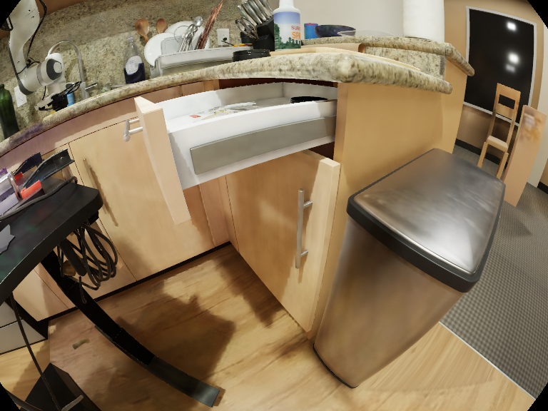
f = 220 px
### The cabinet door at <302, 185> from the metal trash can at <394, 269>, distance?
roughly 0.217 m

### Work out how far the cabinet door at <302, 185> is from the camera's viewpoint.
Looks like 0.408 m.

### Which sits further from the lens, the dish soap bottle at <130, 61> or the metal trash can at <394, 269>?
The dish soap bottle is deeper.

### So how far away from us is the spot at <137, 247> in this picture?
0.770 m, roughly.

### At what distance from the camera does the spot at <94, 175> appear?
Depth: 0.564 m.

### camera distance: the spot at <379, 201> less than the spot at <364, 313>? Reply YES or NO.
YES.

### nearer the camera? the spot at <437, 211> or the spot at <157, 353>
The spot at <437, 211>.

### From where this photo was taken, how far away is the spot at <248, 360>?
0.663 m, roughly.

